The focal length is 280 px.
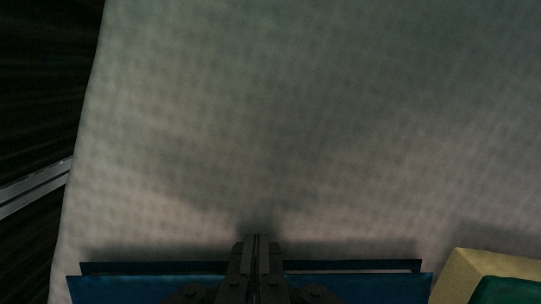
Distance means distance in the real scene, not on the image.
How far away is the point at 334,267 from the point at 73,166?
0.556 ft

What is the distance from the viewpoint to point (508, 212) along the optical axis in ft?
0.570

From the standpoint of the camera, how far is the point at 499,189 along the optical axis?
0.556 feet

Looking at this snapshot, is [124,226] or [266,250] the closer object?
[266,250]

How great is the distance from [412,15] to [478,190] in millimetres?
109

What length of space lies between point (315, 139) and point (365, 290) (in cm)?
9.3

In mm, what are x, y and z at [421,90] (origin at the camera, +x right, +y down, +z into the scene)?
(81, -33, 153)

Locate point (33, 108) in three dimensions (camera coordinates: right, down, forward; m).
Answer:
(-0.345, -0.063, 0.411)

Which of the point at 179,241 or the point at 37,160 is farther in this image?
the point at 37,160

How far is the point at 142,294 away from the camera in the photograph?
16.7cm

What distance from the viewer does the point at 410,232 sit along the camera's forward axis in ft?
0.581

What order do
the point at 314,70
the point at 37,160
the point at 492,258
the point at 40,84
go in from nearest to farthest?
the point at 314,70 → the point at 492,258 → the point at 40,84 → the point at 37,160

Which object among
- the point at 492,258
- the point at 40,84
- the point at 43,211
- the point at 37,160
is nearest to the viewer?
the point at 492,258

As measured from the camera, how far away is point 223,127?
6.22 inches

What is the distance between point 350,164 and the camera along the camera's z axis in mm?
164

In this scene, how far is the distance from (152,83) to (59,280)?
14.8 centimetres

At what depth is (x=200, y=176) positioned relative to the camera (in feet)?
0.544

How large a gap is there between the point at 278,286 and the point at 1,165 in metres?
0.479

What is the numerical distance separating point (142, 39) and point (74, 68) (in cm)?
40.6

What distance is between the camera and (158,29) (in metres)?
0.144

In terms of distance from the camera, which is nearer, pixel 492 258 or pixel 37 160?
pixel 492 258

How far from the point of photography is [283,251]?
0.180 metres

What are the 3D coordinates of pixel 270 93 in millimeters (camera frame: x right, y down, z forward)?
(0, -32, 153)
